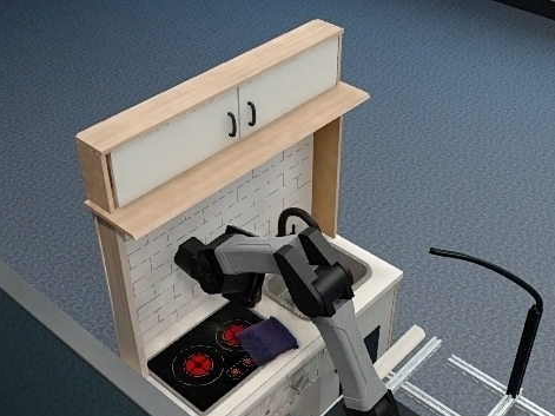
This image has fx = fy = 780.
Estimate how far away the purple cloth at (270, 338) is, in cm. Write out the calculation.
Actual size ≈ 10.5 cm
Opposite edges: (245, 351), (288, 330)
Size in pixels = √((288 − 245)² + (351 − 330)²) = 48 px
Depth = focal length × actual size / size in pixels = 780 × 10.5 / 48 = 170.6 cm
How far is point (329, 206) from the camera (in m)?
1.876
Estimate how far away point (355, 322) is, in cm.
132.5
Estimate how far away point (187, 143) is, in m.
1.386
